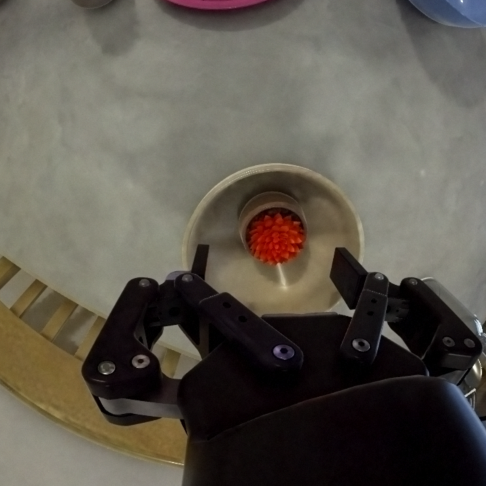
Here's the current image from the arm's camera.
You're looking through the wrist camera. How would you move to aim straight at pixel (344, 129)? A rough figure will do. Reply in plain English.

Aligning the claw with pixel (344, 129) in the gripper frame takes 9 centimeters right and 8 centimeters up.

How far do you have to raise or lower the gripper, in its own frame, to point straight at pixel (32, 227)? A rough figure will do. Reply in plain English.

For the arm to point straight at pixel (32, 227), its up/down shift in the end effector's frame is 3 centimeters down.

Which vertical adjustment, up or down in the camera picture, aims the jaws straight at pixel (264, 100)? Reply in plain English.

To be aimed dead at pixel (264, 100), I should move in my camera view up.

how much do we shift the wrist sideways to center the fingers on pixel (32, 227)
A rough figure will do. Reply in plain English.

With respect to the gripper tips, the lateral displacement of pixel (32, 227) is 29 centimeters left.

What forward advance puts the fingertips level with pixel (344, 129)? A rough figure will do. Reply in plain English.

The gripper's remaining advance to be level with pixel (344, 129) is 10 centimeters.

